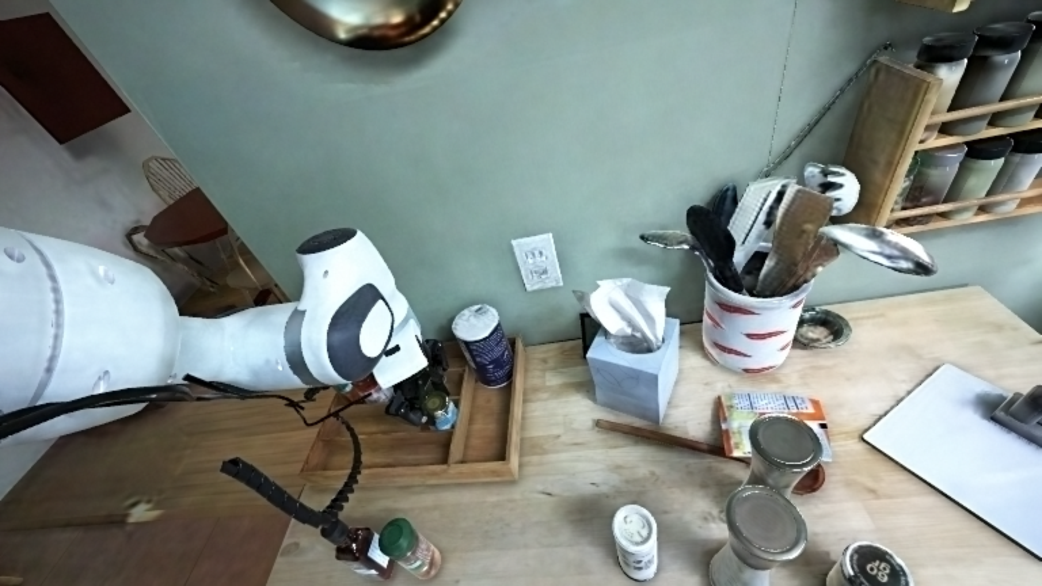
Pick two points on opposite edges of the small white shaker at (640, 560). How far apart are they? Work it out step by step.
Real size ≈ 4.8 cm
Endpoints: (617, 560), (658, 560)
Size in the image = 658 - 617 = 41 px
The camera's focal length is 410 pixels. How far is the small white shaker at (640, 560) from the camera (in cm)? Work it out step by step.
Distance = focal length · real size / size in the image = 410 · 4.8 / 41 = 48.0 cm
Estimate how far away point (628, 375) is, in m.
0.61
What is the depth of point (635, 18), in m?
0.48
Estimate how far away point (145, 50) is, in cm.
50.5
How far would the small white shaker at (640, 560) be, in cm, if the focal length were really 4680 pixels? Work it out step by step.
Distance = focal length · real size / size in the image = 4680 · 4.8 / 41 = 547.9 cm
